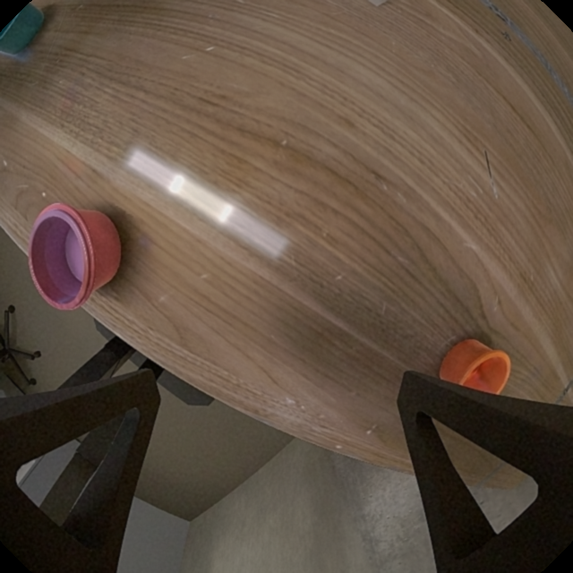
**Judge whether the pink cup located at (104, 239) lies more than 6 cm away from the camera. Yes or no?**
Yes

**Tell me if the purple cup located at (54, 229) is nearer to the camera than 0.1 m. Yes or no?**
No

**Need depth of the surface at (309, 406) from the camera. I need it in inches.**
7.8

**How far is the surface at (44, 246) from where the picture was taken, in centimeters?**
12.9

